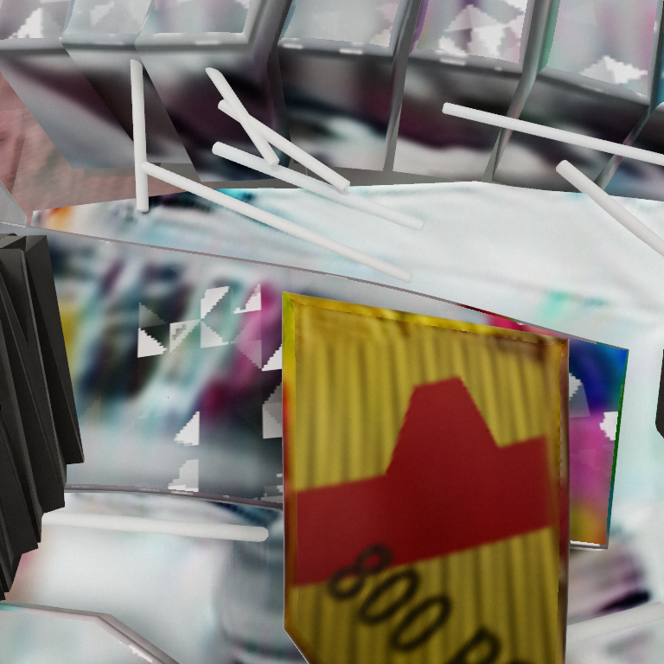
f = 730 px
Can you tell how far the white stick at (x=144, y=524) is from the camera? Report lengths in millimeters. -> Roughly 160 millimeters.
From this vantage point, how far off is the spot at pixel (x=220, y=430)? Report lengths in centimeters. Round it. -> Close to 16 centimeters.
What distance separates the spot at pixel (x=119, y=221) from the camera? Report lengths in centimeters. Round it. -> Maybe 18 centimeters.
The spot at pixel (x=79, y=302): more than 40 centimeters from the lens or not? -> No
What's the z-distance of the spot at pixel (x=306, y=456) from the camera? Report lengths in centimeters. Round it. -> Roughly 14 centimeters from the viewpoint.
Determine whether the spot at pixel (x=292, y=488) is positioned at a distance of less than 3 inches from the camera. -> No
